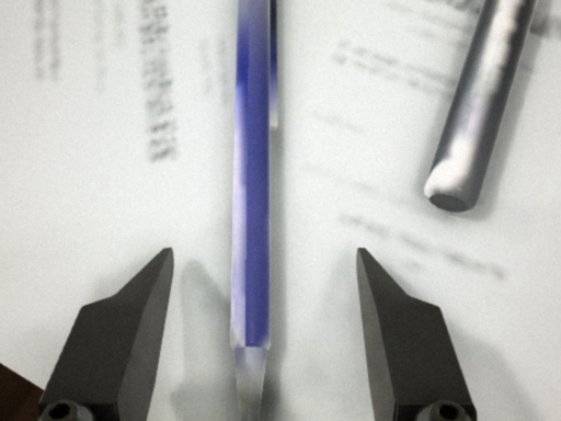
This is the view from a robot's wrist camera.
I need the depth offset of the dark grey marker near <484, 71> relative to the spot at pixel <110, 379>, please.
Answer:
Approximately 2.4 inches.
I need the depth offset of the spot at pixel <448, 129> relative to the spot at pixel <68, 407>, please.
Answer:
Approximately 2.8 inches.
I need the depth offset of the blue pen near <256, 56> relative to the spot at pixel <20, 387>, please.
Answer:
Approximately -10.9 inches.
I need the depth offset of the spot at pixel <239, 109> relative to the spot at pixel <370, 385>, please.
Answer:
Approximately 1.5 inches.
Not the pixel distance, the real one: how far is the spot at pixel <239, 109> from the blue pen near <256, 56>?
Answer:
It's about 0.6 inches.
